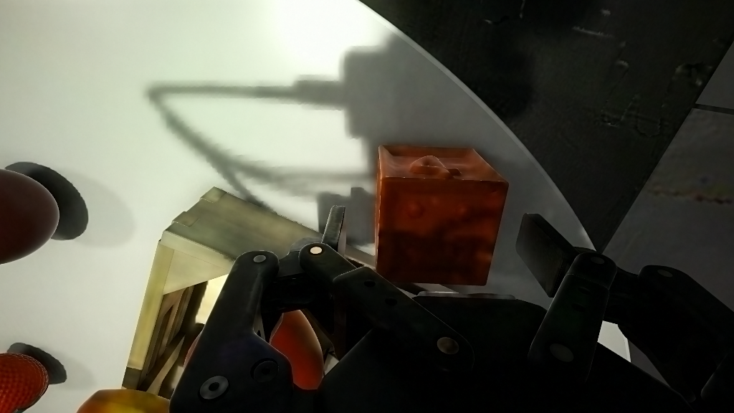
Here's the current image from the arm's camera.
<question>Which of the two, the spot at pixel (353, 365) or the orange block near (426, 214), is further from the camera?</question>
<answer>the orange block near (426, 214)</answer>
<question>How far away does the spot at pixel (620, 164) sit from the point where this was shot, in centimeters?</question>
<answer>93.8 centimetres</answer>
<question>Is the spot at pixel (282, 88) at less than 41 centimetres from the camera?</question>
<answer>yes</answer>
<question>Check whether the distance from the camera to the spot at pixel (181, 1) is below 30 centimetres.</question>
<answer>yes</answer>
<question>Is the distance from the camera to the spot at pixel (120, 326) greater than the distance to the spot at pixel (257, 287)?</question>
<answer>yes</answer>
